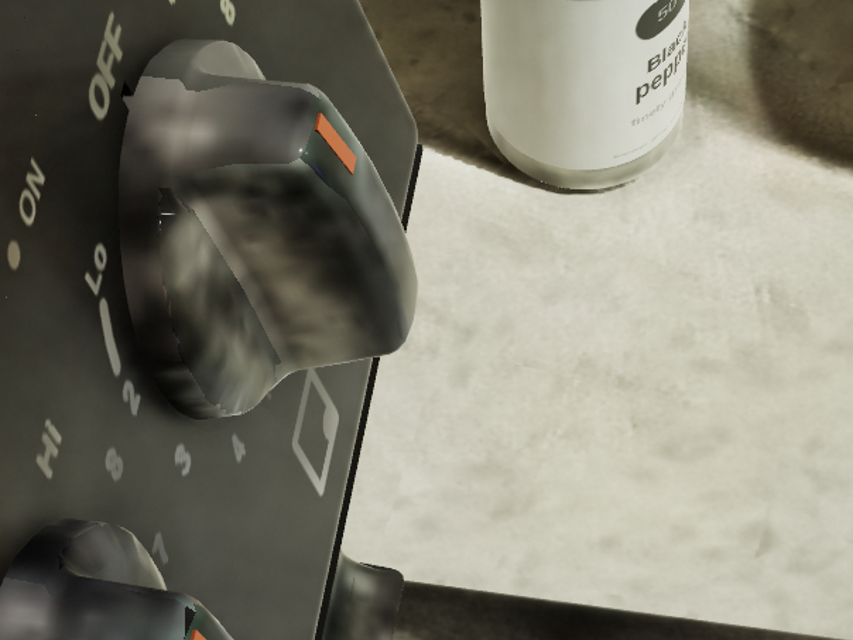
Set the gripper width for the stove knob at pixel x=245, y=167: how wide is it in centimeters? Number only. 3.5
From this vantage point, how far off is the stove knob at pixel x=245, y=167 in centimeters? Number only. 43.5
